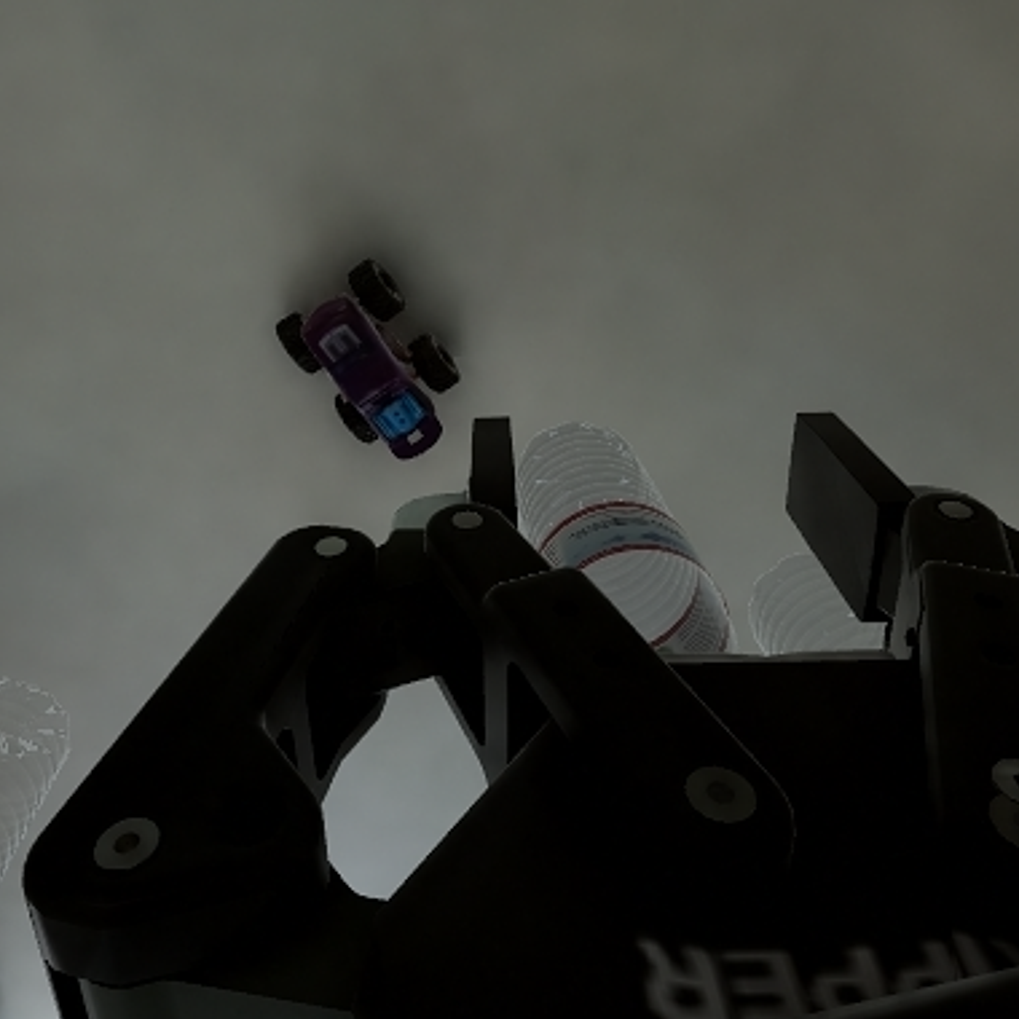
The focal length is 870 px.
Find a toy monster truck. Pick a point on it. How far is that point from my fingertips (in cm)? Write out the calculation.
Where the fingertips would meet: pixel (645, 450), depth ≈ 17.2 cm
Toy monster truck: pixel (357, 376), depth ≈ 35.5 cm
Forward = object depth - fingertip depth = 35.5 - 17.2 = 18.3 cm
Right of the fingertips ≈ -8.6 cm
Down from the fingertips ≈ -1.7 cm
Total distance = √(forward² + right² + down²) = √(18.3² + (-8.6)² + (-1.7)²) = 20.3 cm
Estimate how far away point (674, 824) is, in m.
0.068
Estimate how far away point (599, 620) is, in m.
0.092
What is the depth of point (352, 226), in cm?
38.4
